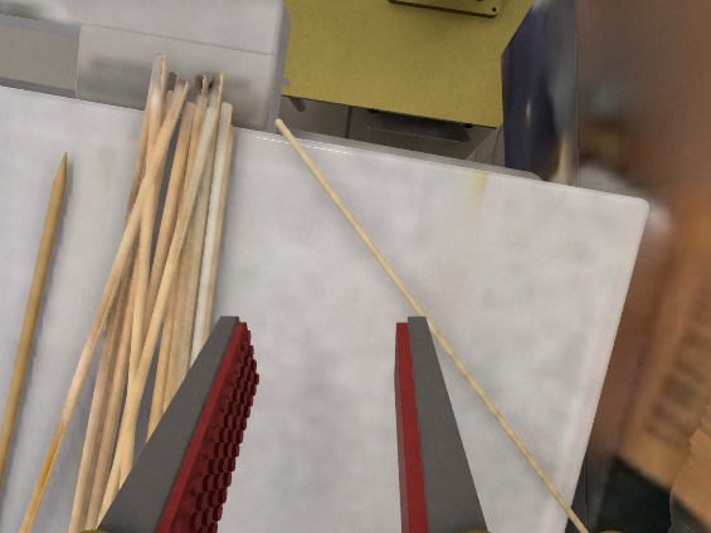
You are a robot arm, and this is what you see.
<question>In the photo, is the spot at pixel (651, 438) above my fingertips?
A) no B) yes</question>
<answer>A) no</answer>
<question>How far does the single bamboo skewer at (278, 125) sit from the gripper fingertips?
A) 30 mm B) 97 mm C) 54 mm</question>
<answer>B) 97 mm</answer>
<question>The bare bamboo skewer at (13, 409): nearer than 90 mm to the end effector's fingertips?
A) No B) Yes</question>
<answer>A) No</answer>
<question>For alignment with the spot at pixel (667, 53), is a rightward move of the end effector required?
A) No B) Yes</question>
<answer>B) Yes</answer>
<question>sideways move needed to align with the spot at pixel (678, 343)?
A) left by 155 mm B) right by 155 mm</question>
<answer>B) right by 155 mm</answer>
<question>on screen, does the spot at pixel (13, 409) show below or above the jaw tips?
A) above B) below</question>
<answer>B) below</answer>
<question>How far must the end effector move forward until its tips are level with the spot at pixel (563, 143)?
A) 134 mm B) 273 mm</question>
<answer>A) 134 mm</answer>
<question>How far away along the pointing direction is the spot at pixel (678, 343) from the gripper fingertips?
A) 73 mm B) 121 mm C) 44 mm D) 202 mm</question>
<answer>A) 73 mm</answer>
